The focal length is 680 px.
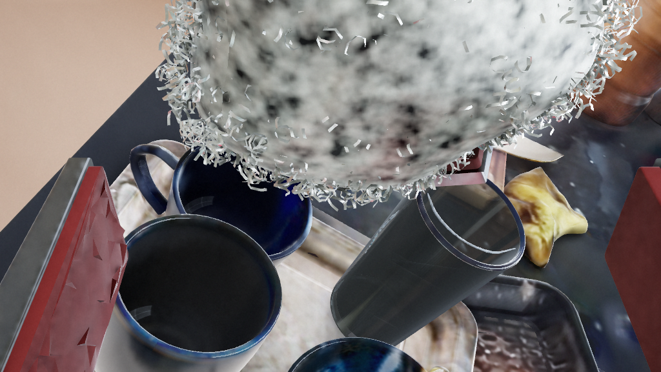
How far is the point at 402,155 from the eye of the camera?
0.396ft

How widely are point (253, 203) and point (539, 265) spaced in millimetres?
259

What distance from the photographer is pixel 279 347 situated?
407 mm

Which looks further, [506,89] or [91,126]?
[91,126]

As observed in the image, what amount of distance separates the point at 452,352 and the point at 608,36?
35.0 centimetres

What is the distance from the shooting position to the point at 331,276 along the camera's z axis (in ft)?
1.515

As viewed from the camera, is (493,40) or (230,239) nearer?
(493,40)

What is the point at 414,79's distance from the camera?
0.108 metres

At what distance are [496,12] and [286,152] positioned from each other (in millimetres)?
43

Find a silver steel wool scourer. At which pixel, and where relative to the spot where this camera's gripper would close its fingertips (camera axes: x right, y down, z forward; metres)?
(376, 127), offset (0.001, -0.014, 0.001)

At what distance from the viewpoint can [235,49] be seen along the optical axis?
0.362ft

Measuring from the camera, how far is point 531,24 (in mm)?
107

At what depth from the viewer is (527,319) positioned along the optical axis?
0.499 m

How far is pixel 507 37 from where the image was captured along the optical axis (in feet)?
0.350

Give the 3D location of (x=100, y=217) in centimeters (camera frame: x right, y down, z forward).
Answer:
(-3.6, 0.5, 10.5)

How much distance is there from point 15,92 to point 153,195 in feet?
4.958

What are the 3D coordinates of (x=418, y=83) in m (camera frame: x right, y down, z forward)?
(0.014, -0.016, 0.109)

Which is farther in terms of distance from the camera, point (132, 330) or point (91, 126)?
point (91, 126)
